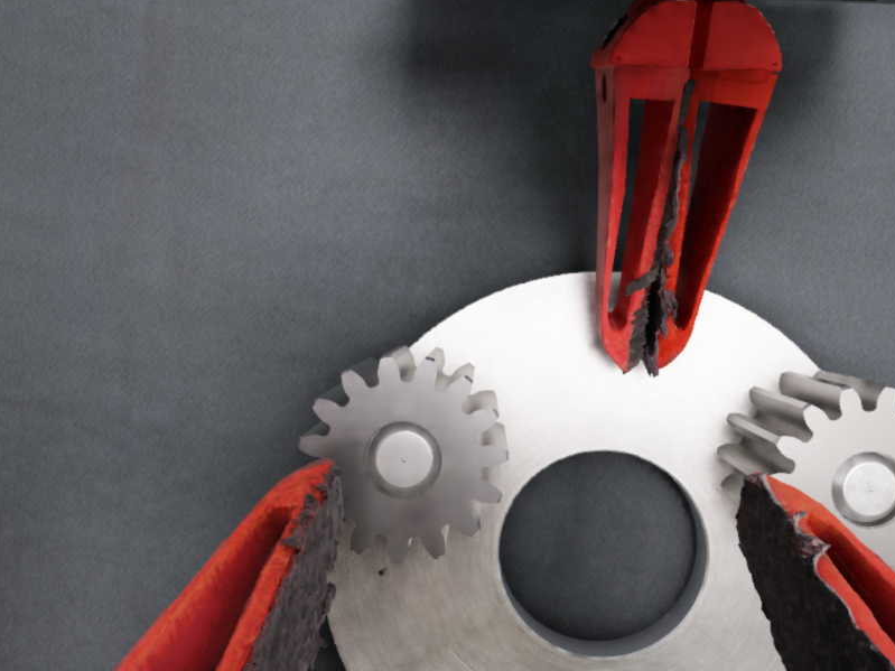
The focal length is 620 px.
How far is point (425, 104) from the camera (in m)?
0.155
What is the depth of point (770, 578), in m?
0.081
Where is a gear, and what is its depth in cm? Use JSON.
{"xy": [437, 408], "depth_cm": 12.3}
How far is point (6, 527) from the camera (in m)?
0.158
